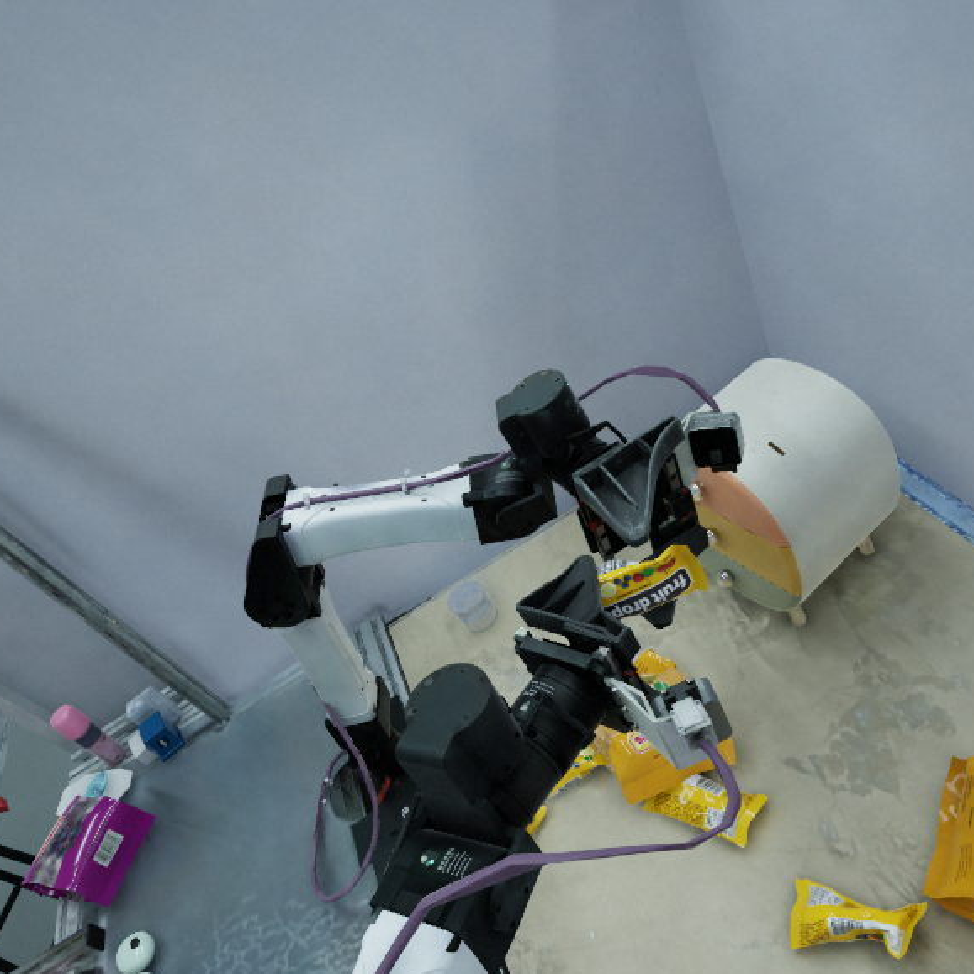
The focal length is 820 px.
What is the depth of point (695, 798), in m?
0.879
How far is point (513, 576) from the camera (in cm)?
125.0
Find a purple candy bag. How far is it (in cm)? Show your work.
Pixel: (106, 831)
Opposite edges: (63, 898), (115, 799)
Size in the image = sqrt((115 - 63)^2 + (898 - 799)^2) = 112 px
True size: about 16.1 cm
Distance = focal length * true size / size in the image = 820 * 16.1 / 112 = 117.9 cm
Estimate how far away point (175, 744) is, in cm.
130.1
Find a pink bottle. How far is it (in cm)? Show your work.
Pixel: (91, 739)
Opposite edges: (55, 711), (123, 760)
Size in the image = sqrt((123 - 55)^2 + (760 - 711)^2) = 84 px
True size: about 13.6 cm
Distance = focal length * true size / size in the image = 820 * 13.6 / 84 = 132.8 cm
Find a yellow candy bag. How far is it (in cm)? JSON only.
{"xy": [618, 598], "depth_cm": 63.6}
